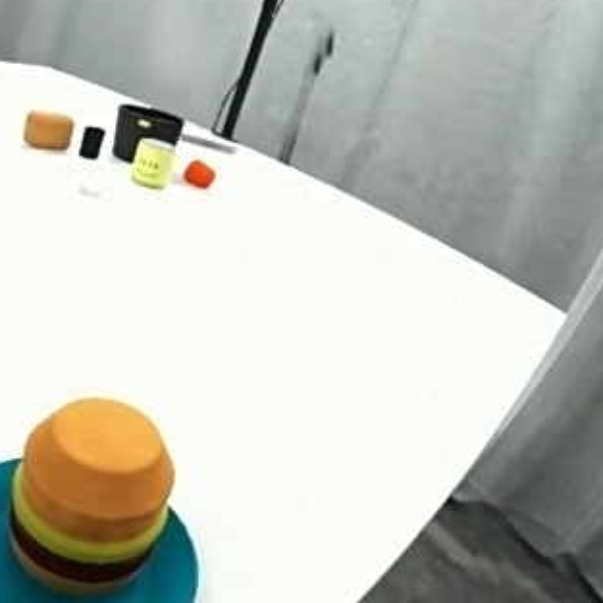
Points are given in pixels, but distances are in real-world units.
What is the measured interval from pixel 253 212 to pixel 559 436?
1.308 meters

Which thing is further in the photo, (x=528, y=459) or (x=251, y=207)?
(x=528, y=459)

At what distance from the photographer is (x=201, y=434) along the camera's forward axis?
0.279 metres

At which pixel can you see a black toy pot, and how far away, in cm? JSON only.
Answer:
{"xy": [128, 116], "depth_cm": 67.7}

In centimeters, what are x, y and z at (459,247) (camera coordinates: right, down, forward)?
(46.1, -14.8, 159.7)

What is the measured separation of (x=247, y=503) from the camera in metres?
0.247

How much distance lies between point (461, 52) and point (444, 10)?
0.144 metres

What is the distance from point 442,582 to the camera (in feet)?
4.466

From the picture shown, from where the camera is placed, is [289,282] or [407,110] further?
[407,110]

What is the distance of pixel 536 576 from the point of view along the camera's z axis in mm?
1503

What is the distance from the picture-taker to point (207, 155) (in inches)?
36.27

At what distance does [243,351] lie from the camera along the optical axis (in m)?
0.371

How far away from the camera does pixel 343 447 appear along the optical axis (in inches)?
12.46

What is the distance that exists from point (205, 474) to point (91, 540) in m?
0.104

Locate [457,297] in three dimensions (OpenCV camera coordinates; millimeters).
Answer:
(192, -4, 678)

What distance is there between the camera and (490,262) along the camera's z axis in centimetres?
156.5

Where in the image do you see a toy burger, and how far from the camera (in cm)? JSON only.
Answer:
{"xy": [74, 526], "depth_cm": 14.7}

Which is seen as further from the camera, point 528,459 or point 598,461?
point 528,459

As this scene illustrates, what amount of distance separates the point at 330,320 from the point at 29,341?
0.254 metres
